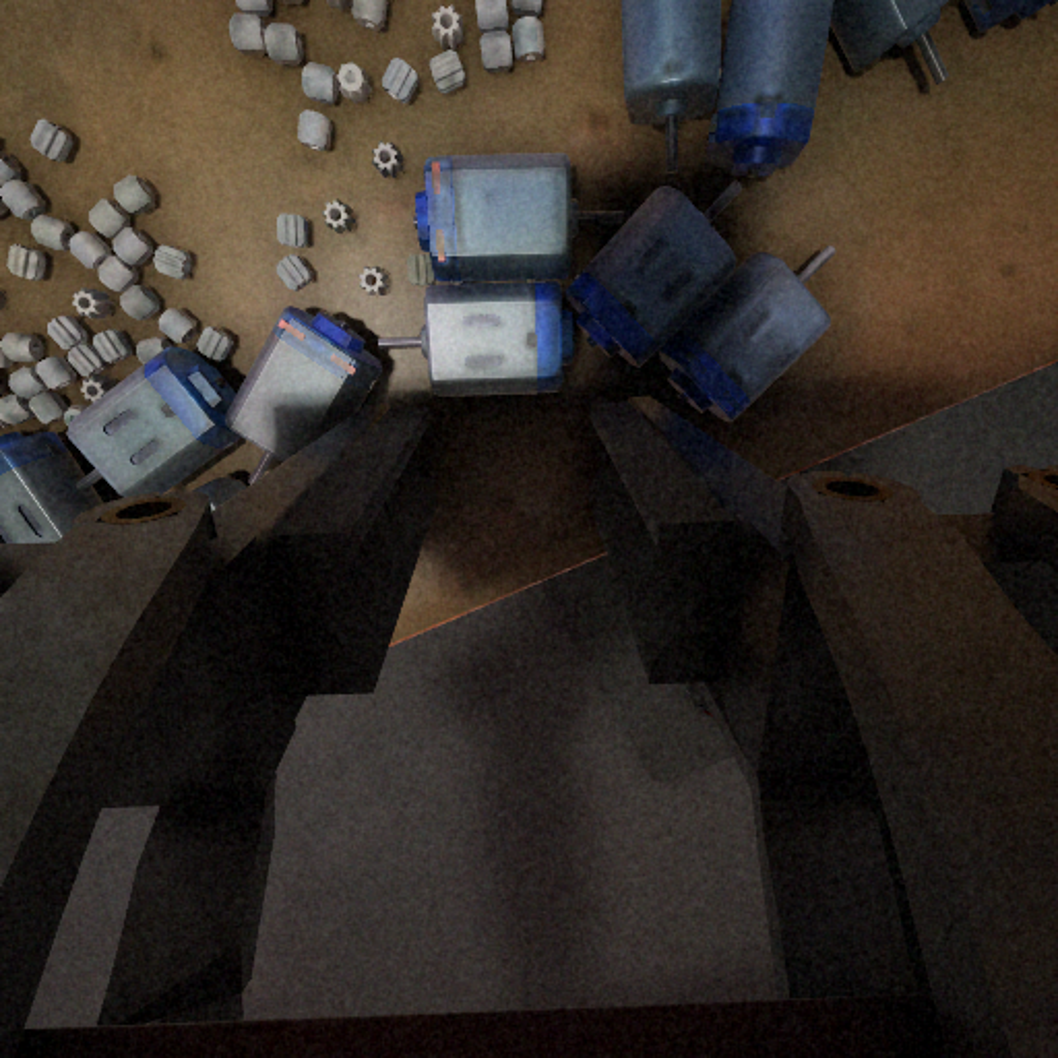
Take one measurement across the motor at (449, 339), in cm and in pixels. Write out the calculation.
Actual size: about 3.6 cm
Opposite edges: (378, 341), (576, 336)
Apparent size = sqrt((576 - 378)^2 + (341 - 336)^2) = 198 px
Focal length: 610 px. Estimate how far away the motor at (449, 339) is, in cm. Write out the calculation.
Depth = focal length * actual size / apparent size = 610 * 3.6 / 198 = 11.1 cm
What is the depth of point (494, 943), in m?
1.15
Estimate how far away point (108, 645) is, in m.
0.03
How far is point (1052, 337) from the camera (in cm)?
12.3
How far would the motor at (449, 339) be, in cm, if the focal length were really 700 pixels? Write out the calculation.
Depth = focal length * actual size / apparent size = 700 * 3.6 / 198 = 12.7 cm
